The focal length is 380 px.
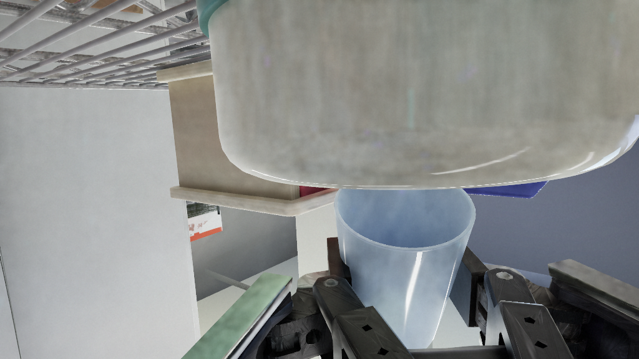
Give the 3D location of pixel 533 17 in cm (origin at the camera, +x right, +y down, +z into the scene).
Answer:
(3.6, -2.7, 6.4)

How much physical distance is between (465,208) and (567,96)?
76 millimetres

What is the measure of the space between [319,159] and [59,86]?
1.432 feet

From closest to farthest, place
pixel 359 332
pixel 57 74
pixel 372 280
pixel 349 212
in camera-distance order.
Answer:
1. pixel 359 332
2. pixel 372 280
3. pixel 349 212
4. pixel 57 74

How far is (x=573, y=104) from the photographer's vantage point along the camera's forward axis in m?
0.07

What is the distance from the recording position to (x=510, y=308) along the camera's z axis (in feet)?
0.32

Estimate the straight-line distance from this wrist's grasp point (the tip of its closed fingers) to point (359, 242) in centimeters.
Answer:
5.2

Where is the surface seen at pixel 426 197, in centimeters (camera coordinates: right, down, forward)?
(4.4, 0.8, 15.8)

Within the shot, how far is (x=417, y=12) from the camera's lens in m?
0.07

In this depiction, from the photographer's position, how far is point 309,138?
0.08 meters

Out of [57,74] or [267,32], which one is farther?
[57,74]

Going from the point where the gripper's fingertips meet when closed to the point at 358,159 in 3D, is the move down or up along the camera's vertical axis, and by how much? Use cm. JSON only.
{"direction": "up", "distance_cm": 3.7}

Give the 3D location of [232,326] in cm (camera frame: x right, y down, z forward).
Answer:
(-2.2, 3.7, 9.6)

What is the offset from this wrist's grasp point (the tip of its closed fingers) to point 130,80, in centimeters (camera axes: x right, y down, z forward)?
(-22.9, -13.8, 23.0)

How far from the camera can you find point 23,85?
37.9 centimetres

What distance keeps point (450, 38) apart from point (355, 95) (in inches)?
0.73

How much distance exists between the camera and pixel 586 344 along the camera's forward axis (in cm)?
11.7

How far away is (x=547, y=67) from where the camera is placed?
66 mm

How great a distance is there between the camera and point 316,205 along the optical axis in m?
0.27

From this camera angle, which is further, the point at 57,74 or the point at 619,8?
the point at 57,74

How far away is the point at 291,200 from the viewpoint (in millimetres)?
263

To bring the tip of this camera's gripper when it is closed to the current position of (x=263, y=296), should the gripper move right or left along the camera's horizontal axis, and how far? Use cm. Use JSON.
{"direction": "left", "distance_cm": 4.7}

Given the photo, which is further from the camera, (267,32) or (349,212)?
(349,212)

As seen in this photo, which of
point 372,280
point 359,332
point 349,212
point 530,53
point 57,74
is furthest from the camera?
point 57,74

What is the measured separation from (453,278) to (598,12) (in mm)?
95

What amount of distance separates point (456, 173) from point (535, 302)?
6.1 cm
